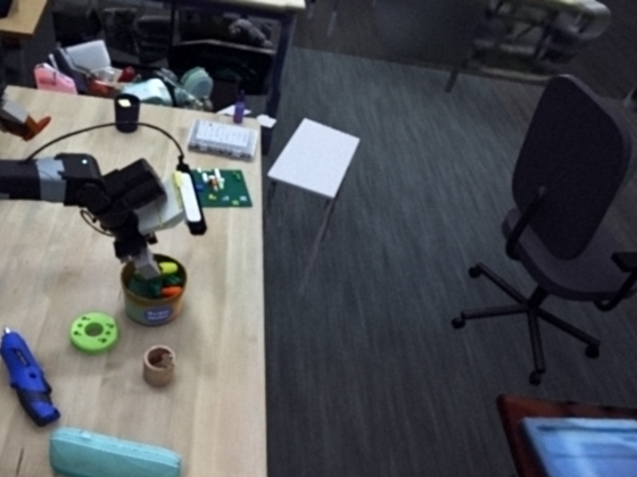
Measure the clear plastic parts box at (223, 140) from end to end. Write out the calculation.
True size: about 18.7 cm
Edges: (190, 134), (254, 146)
Size in pixels = sqrt((254 - 190)^2 + (146 - 134)^2) = 65 px
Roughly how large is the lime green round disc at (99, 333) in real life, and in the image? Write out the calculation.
True size: about 9.0 cm
Edges: (69, 333), (116, 333)
Size in pixels = 116 - 69 = 47 px
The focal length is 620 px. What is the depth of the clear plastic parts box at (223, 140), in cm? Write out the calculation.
Distance = focal length * true size / size in pixels = 620 * 18.7 / 65 = 178.4 cm
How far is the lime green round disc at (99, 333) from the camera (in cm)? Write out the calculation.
Distance = focal length * true size / size in pixels = 620 * 9.0 / 47 = 118.7 cm
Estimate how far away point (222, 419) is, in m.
1.155
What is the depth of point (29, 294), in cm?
128.6
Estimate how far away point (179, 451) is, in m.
1.093
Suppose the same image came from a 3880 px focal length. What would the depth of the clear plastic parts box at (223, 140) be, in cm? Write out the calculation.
Distance = focal length * true size / size in pixels = 3880 * 18.7 / 65 = 1116.2 cm
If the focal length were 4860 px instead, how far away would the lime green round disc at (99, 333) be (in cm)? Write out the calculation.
Distance = focal length * true size / size in pixels = 4860 * 9.0 / 47 = 930.6 cm
